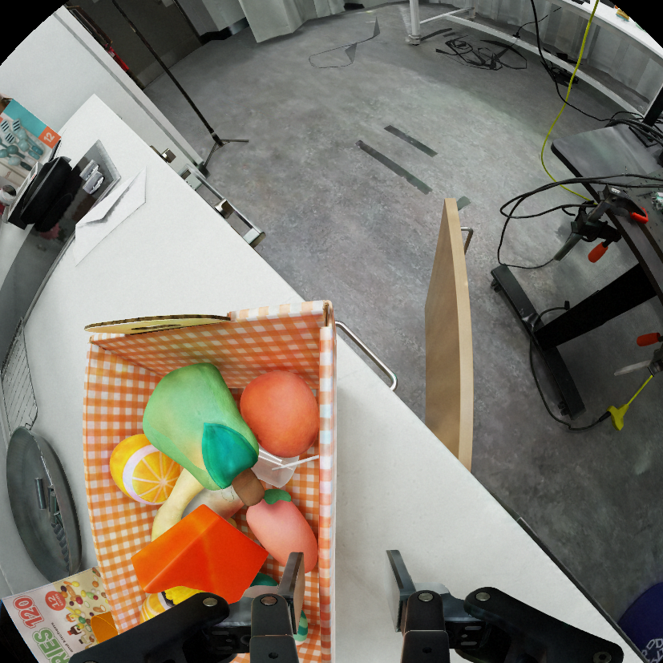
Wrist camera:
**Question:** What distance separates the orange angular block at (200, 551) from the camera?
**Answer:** 133 millimetres

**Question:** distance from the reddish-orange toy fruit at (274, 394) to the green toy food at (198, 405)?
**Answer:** 44 millimetres

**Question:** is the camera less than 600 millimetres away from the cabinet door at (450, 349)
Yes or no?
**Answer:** Yes

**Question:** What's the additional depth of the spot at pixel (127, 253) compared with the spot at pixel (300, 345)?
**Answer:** 158 millimetres

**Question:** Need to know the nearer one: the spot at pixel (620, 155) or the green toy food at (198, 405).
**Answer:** The green toy food at (198, 405)

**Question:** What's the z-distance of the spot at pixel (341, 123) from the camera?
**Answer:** 1441 millimetres

